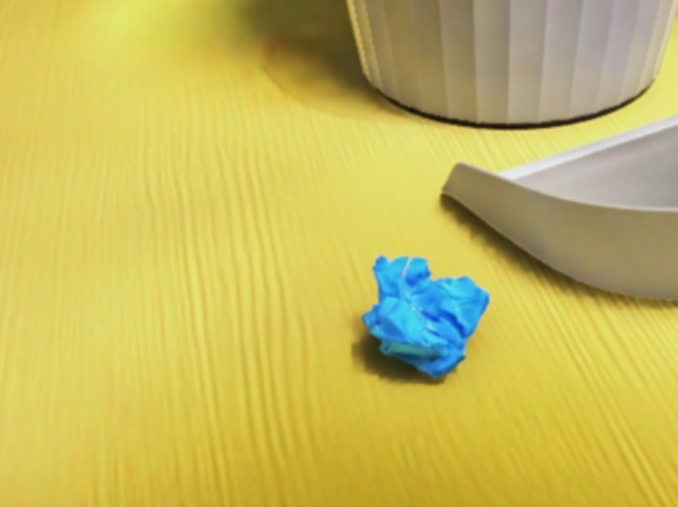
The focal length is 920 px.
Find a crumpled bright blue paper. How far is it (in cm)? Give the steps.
Position in the image: (426, 337)
Opposite edges: (378, 296), (471, 336)
Span in the image = √((471 - 378)² + (336 - 296)²) = 101 px
Physical span ≈ 3.9 cm
Depth = focal length × physical span / span in the image = 920 × 3.9 / 101 = 35.5 cm
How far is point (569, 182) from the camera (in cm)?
45.5
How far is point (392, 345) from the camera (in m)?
0.351
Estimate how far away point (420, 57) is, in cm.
48.7
